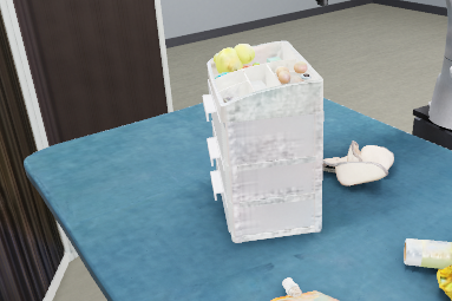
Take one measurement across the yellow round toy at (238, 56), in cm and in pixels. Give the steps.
Real span ≈ 6.4 cm
Edges: (216, 64), (254, 52)
Apparent span = √((254 - 216)² + (64 - 52)²) = 40 px
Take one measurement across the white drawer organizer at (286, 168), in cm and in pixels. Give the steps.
Real span ≈ 31.8 cm
Edges: (258, 44), (278, 237)
Apparent span = √((278 - 258)² + (237 - 44)²) = 194 px
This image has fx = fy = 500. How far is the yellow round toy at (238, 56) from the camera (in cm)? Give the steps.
Depth = focal length · real span / apparent span = 500 · 6.4 / 40 = 80.0 cm
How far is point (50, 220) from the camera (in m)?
1.75
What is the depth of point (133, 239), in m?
0.79
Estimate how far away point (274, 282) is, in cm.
68.6
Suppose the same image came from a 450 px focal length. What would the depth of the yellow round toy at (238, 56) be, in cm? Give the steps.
Depth = focal length · real span / apparent span = 450 · 6.4 / 40 = 72.0 cm
